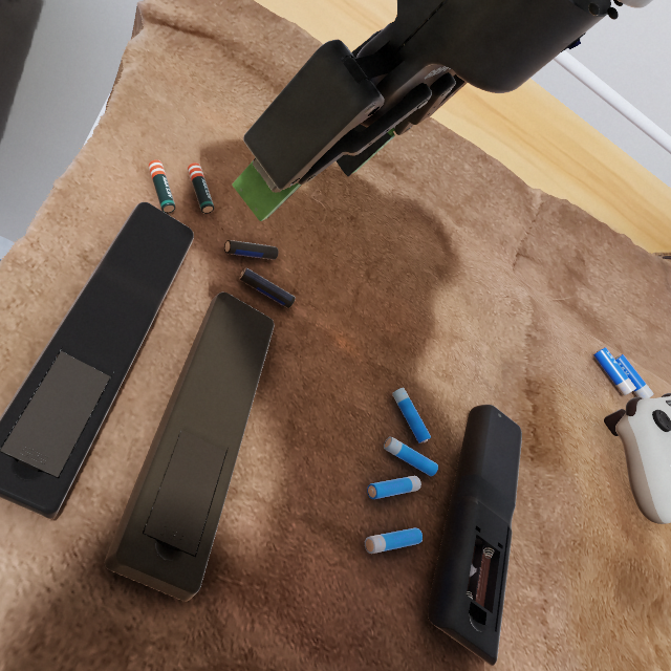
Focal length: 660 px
From where this photo was taken, how far away is the blue battery at (387, 489) in centimeters? No need to be exact.
Answer:
44
From where this photo was taken, how far away is the black tv remote at (128, 275) in centimeters? No need to be exact.
Answer:
41
From where this photo was taken, how far away is the remote control at (218, 354) in centimeters? No need to be exact.
Answer:
42
From where this photo was taken, how far away is the black remote control at (482, 486) in centimeters? No need to be exact.
Answer:
48
From where this photo was taken, how far away is the white game controller in centimeters? No need to be exact.
Answer:
55
3 centimeters wide hole, the black tv remote at (128, 275) pass or not
Return a boolean.
Answer:
false
how far apart the blue battery at (387, 489) and the white game controller at (667, 462)
Use centimeters. No need to be exact.
Answer:
27
Not the length, the width: how wide is the black remote control at (482, 486) in centimeters? No need to be exact.
Answer:
5
